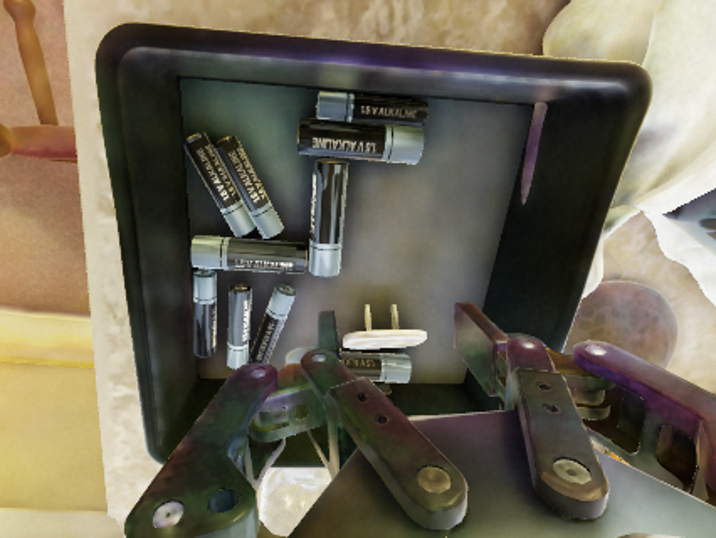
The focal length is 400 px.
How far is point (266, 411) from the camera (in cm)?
11.5
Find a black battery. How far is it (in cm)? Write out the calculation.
Location: (330, 170)
Opposite edges: (322, 275), (331, 158)
Size in pixels = sqrt((331 - 322)^2 + (275 - 158)^2) = 117 px
Actual size ≈ 5.0 cm
Distance from the camera = focal length * actual size / size in pixels = 400 * 5.0 / 117 = 17.1 cm
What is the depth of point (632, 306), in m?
0.204
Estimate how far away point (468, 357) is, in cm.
15.6
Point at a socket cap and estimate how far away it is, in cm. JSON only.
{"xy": [385, 338], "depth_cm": 17.5}
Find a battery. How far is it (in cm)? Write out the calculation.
Location: (221, 184)
Opposite edges: (192, 136), (248, 233)
Size in pixels = sqrt((248 - 192)^2 + (233 - 136)^2) = 112 px
Actual size ≈ 4.4 cm
Distance from the camera = focal length * actual size / size in pixels = 400 * 4.4 / 112 = 15.7 cm
